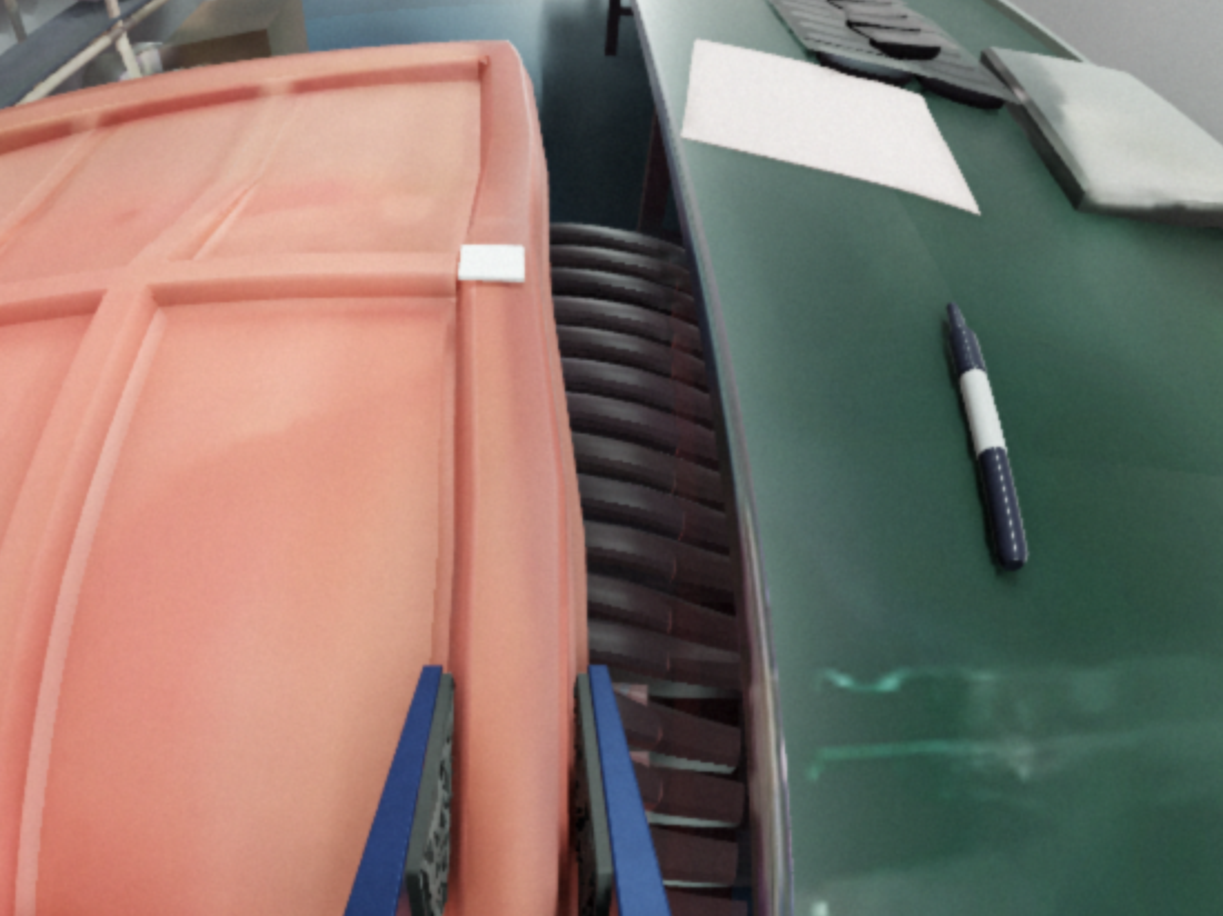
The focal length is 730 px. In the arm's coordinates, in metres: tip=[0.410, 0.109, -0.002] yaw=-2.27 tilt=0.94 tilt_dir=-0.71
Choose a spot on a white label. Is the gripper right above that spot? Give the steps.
White label: pixel (494, 259)
Spot straight below the gripper: (514, 806)
Error right in the picture ≈ -0.008 m
Error up in the picture ≈ 0.116 m
Picture right, in the arm's axes = (cos(yaw), sin(yaw)) = (cos(-2.27), sin(-2.27)) = (-0.644, -0.765)
Picture up, in the arm's axes = (-sin(yaw), cos(yaw)) = (0.765, -0.644)
Move = error right · picture right + error up · picture up = -0.008 · (-0.644, -0.765) + 0.116 · (0.765, -0.644) = (0.094, -0.069) m
New position = tip + move = (0.410, 0.109) + (0.094, -0.069) = (0.504, 0.040) m
Length of the move = √(0.094² + (-0.069)²) = 0.117 m
Lined up (within 0.02 m)? 0.117 ≥ 0.02, so no
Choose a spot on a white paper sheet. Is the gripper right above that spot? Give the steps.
White paper sheet: pixel (906, 152)
Spot straight below the gripper: (514, 806)
Error right in the picture ≈ 0.246 m
Error up in the picture ≈ 0.361 m
Picture right, in the arm's axes = (cos(yaw), sin(yaw)) = (cos(-2.27), sin(-2.27)) = (-0.644, -0.765)
Picture up, in the arm's axes = (-sin(yaw), cos(yaw)) = (0.765, -0.644)
Move = error right · picture right + error up · picture up = 0.246 · (-0.644, -0.765) + 0.361 · (0.765, -0.644) = (0.118, -0.421) m
New position = tip + move = (0.410, 0.109) + (0.118, -0.421) = (0.528, -0.312) m
Length of the move = √(0.118² + (-0.421)²) = 0.437 m
Lined up (within 0.02 m)? 0.437 ≥ 0.02, so no
